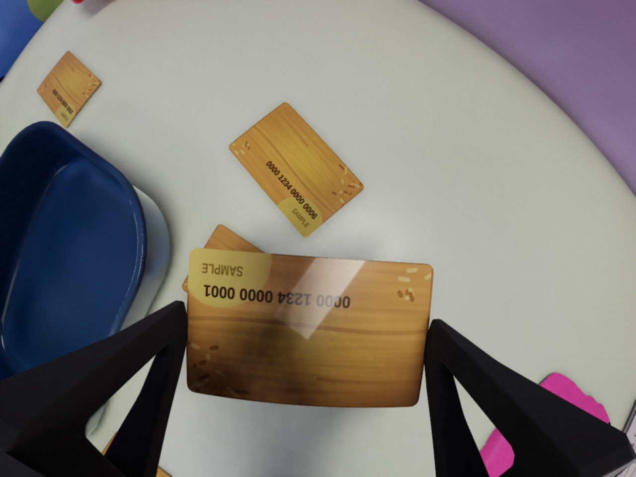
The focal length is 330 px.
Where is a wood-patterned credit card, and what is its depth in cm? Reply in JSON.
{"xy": [307, 333], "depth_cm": 10.8}
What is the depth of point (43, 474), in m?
0.032
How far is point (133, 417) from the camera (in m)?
0.079
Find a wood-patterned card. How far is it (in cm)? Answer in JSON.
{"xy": [289, 175], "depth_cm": 22.0}
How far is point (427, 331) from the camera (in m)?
0.109
